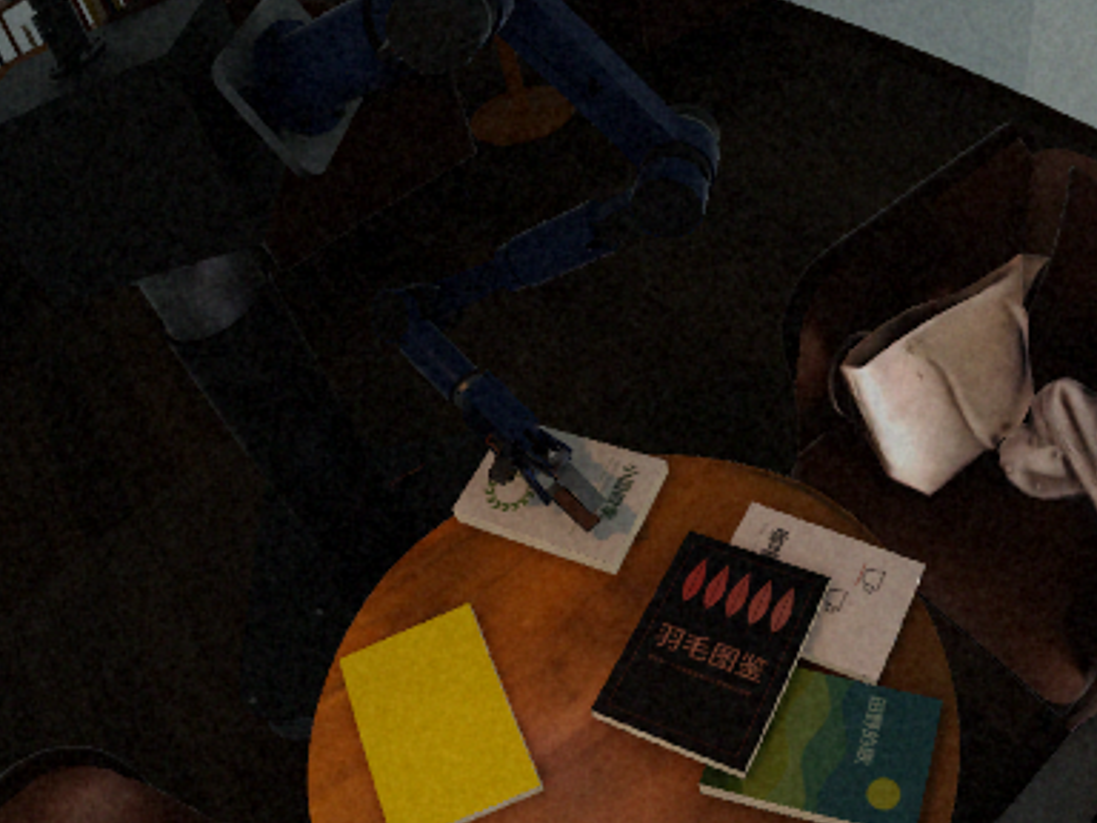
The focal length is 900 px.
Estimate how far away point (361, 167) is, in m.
2.285
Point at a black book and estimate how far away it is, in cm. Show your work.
Pixel: (741, 650)
Edge pixels: (642, 617), (788, 681)
Span in the image = sqrt((788 - 642)**2 + (681 - 617)**2) = 159 px
Actual span ~ 16.5 cm
Depth = focal length * actual span / span in the image = 900 * 16.5 / 159 = 93.4 cm
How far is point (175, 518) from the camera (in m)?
2.140
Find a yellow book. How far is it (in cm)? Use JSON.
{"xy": [461, 738], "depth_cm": 89.7}
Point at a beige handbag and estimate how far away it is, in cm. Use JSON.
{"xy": [907, 395], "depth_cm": 132.5}
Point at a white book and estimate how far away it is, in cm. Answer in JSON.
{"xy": [867, 612], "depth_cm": 91.7}
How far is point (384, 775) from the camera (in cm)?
88.2
